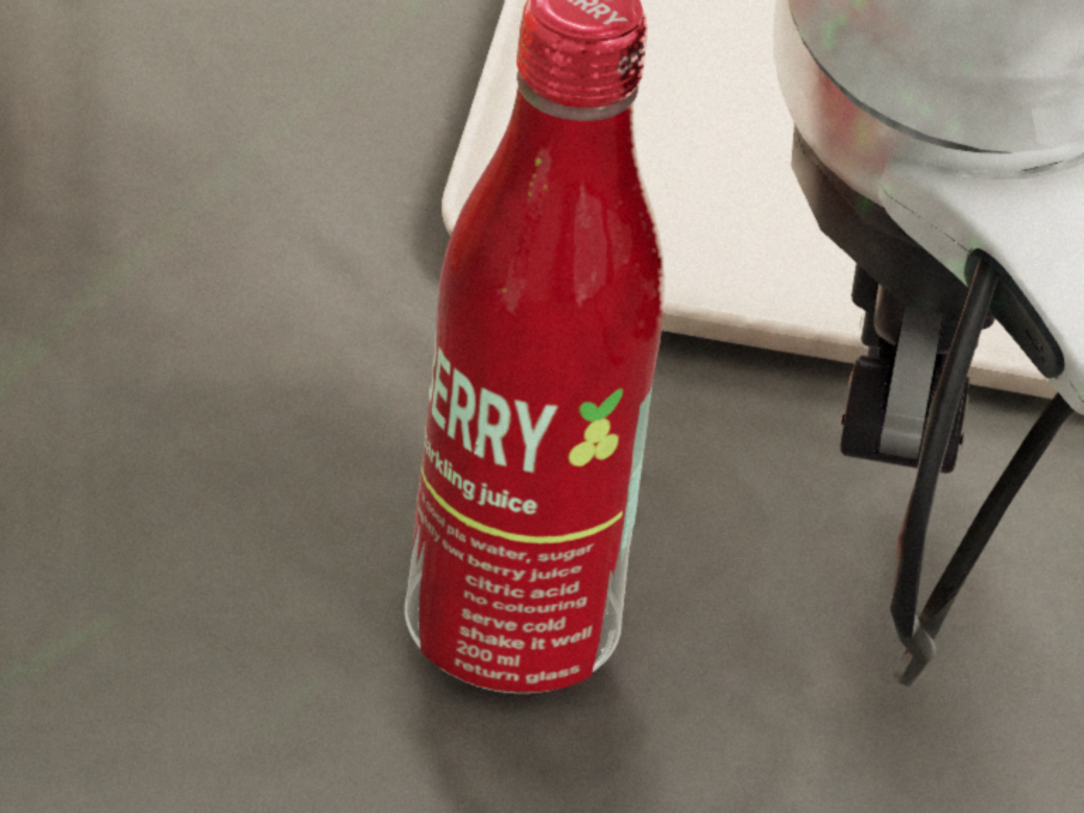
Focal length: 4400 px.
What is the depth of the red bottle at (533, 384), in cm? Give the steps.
Physical size ≈ 5.1 cm
Edges: (432, 374), (650, 397)
Apparent size = √((650 - 432)² + (397 - 374)²) = 219 px
Depth = focal length × physical size / apparent size = 4400 × 5.1 / 219 = 102.5 cm
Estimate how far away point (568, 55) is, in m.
0.961
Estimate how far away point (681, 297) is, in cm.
119.0
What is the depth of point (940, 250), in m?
0.930
